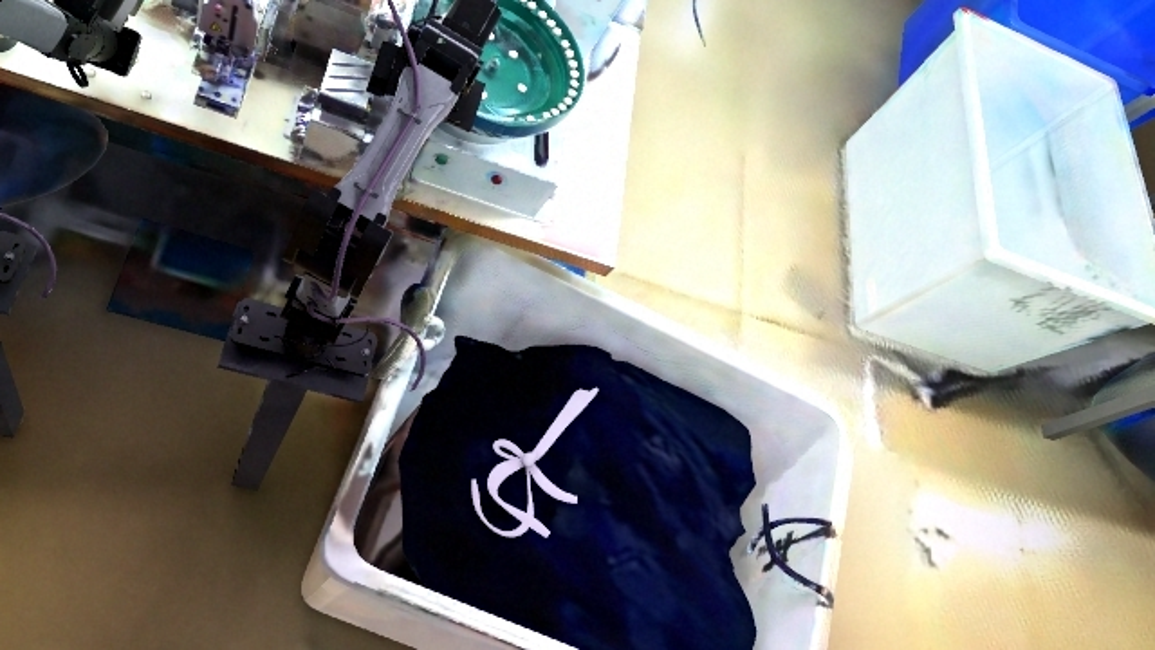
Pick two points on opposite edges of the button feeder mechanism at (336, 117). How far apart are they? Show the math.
True size ~ 18.1 cm
Edge pixels: (321, 164), (356, 57)
Size in the image = sqrt((356 - 321)**2 + (164 - 57)**2) = 113 px
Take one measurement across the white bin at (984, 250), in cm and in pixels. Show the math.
True size ~ 105.7 cm
Edge pixels: (991, 20), (1009, 366)
Size in the image = sqrt((1009 - 991)**2 + (366 - 20)**2) = 346 px
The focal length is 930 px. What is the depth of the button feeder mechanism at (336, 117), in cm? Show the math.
Depth = focal length * true size / size in the image = 930 * 18.1 / 113 = 149.0 cm
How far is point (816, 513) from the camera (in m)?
1.869
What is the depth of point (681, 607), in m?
1.793
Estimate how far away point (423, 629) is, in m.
1.765
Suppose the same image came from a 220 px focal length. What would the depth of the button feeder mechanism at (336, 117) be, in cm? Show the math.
Depth = focal length * true size / size in the image = 220 * 18.1 / 113 = 35.2 cm
